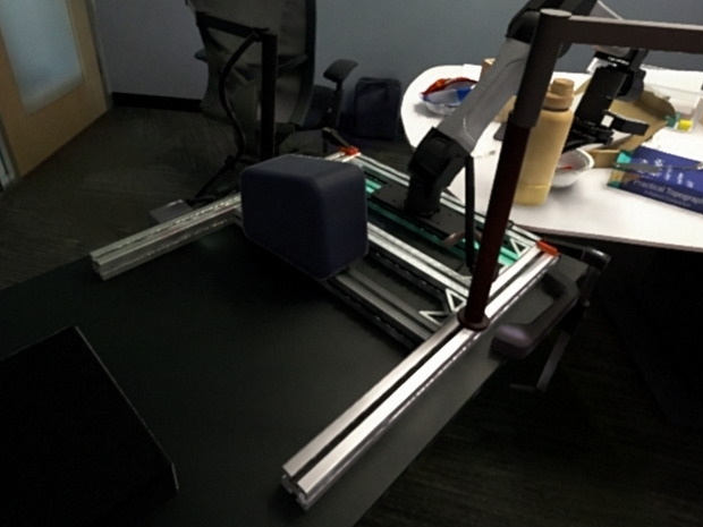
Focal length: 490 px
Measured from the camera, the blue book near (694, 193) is 1.068 m away.
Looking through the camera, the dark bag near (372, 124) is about 2.949 m away.
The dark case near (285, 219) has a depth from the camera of 0.729 m.
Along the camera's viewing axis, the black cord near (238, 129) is 0.887 m out.
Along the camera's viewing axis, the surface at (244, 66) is 1.931 m out.
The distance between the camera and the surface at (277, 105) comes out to 1.963 m.
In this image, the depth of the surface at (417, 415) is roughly 0.626 m.
